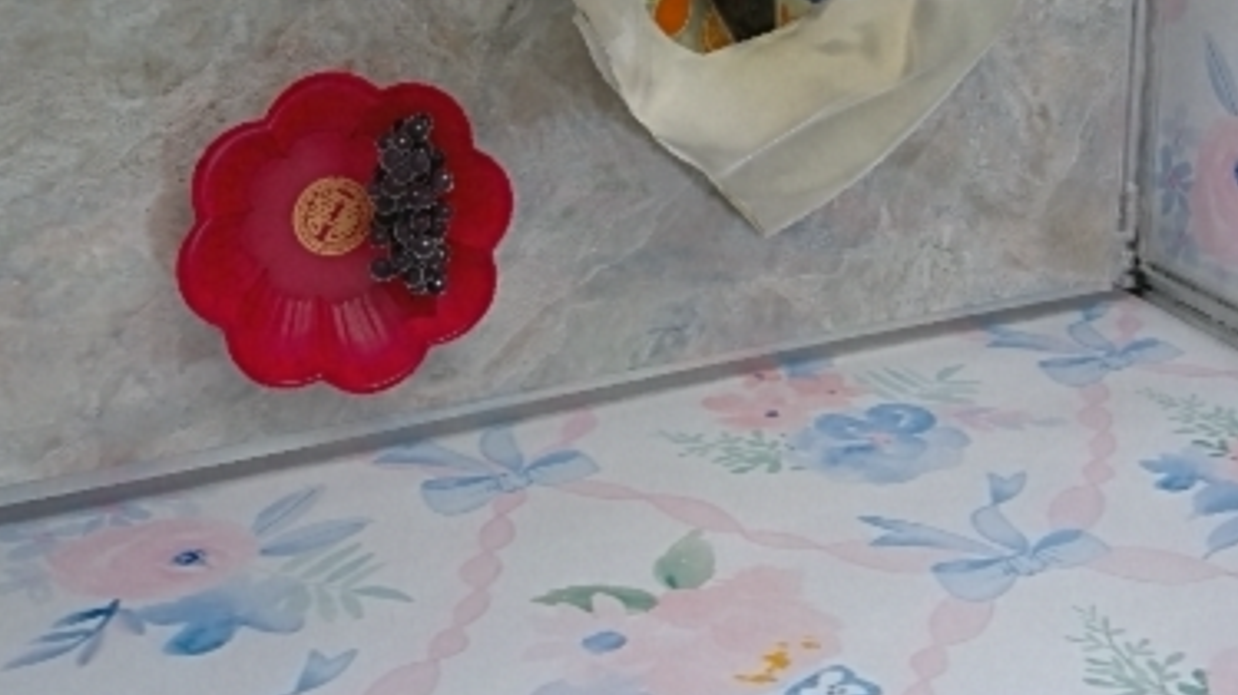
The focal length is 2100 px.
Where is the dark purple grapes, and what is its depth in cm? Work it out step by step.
Location: (408, 203)
Edge pixels: (408, 119), (408, 287)
Apparent size = 287 - 119 = 168 px
True size ≈ 13.0 cm
Depth = focal length · true size / apparent size = 2100 · 13.0 / 168 = 162.5 cm
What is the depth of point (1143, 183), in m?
2.050
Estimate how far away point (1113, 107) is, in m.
1.941
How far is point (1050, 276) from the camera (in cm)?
196.8
